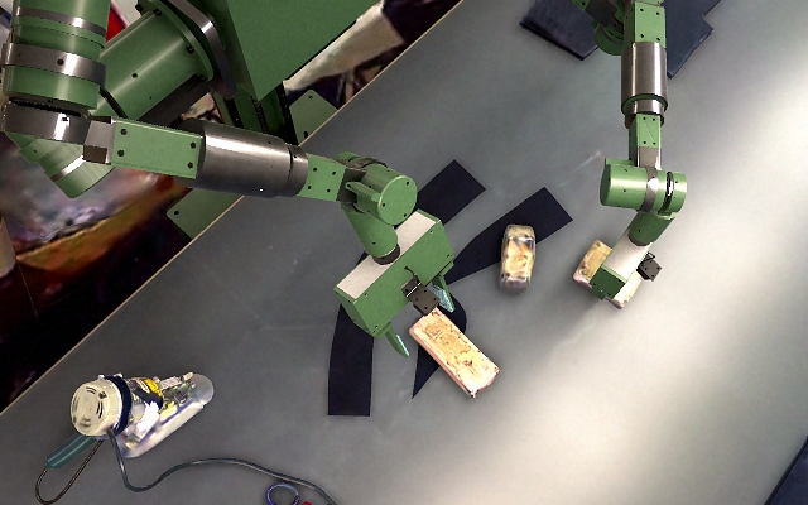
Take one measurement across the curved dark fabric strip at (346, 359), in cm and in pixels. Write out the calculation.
Physical size ≈ 6.8 cm
Opposite edges: (329, 359), (372, 361)
Size in the image = √((372 − 329)² + (361 − 359)²) = 43 px
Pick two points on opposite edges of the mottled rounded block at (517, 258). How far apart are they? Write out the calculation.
Physical size ≈ 5.2 cm
Opposite edges: (501, 257), (533, 259)
Size in the image = √((533 − 501)² + (259 − 257)²) = 32 px
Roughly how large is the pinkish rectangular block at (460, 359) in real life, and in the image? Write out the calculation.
Physical size ≈ 14.5 cm
Opposite edges: (420, 319), (487, 386)
Size in the image = √((487 − 420)² + (386 − 319)²) = 95 px
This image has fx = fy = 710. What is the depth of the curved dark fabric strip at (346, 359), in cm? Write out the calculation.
Depth = focal length × physical size / size in the image = 710 × 6.8 / 43 = 112.3 cm
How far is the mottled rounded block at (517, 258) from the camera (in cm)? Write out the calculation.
Depth = focal length × physical size / size in the image = 710 × 5.2 / 32 = 115.4 cm
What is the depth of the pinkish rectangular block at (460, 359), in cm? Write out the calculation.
Depth = focal length × physical size / size in the image = 710 × 14.5 / 95 = 108.4 cm
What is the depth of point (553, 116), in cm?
131.0
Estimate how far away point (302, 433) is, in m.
1.084
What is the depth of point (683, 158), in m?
1.275
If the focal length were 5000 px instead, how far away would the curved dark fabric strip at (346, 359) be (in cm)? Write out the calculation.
Depth = focal length × physical size / size in the image = 5000 × 6.8 / 43 = 790.7 cm
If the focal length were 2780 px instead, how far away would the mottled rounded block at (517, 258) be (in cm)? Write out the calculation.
Depth = focal length × physical size / size in the image = 2780 × 5.2 / 32 = 451.8 cm
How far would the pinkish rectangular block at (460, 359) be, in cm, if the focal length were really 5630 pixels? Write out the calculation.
Depth = focal length × physical size / size in the image = 5630 × 14.5 / 95 = 859.3 cm
